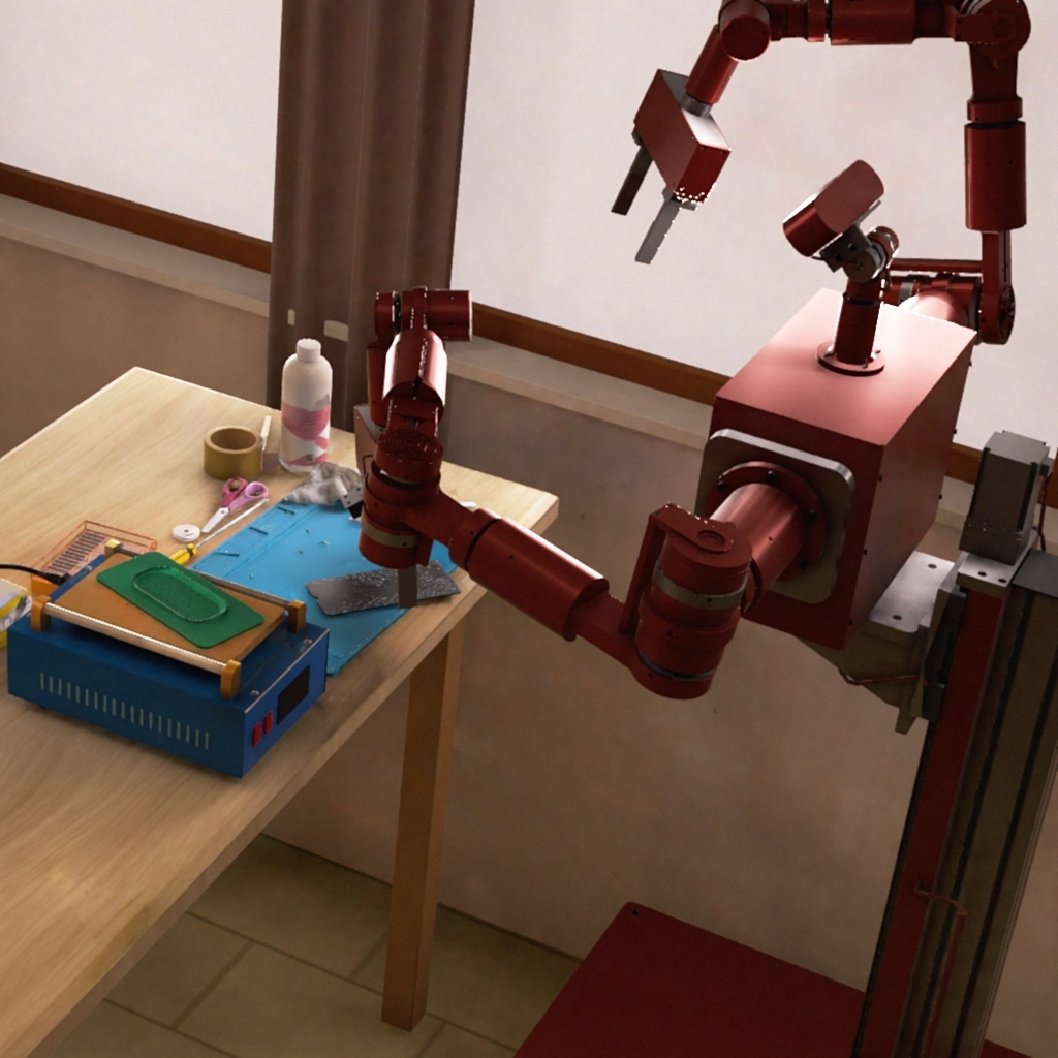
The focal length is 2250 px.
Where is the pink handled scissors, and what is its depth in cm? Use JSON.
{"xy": [229, 507], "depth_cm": 262.2}
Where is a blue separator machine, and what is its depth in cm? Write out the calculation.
Pixel: (136, 661)
Edges: (32, 604), (311, 705)
Size in the image = √((311 - 32)² + (705 - 604)²) = 297 px
Physical size ≈ 29.2 cm
Depth = focal length · physical size / size in the image = 2250 · 29.2 / 297 = 221.2 cm
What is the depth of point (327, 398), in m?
2.681
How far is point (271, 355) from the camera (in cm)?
300.7
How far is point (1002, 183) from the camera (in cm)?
243.8
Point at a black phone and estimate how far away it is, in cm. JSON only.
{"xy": [372, 588], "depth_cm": 250.4}
